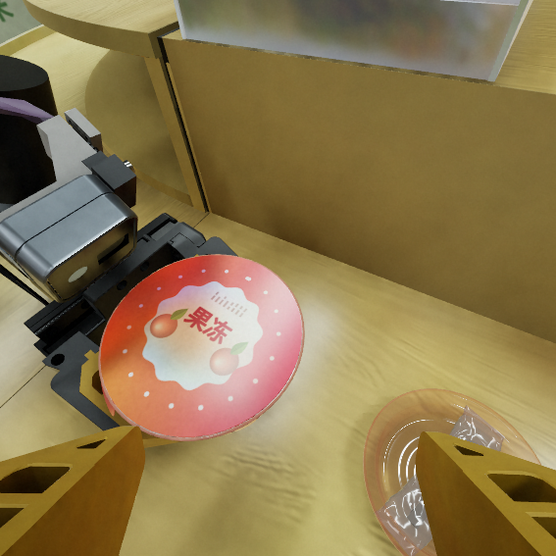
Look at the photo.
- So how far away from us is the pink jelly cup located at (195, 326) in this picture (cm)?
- Approx. 14.3 cm.
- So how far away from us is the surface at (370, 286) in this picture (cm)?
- Approx. 25.8 cm.
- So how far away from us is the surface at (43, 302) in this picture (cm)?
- Approx. 21.0 cm.
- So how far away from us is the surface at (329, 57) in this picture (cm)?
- Approx. 17.3 cm.
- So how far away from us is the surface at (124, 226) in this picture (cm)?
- Approx. 13.0 cm.
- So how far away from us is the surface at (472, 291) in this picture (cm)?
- Approx. 22.5 cm.
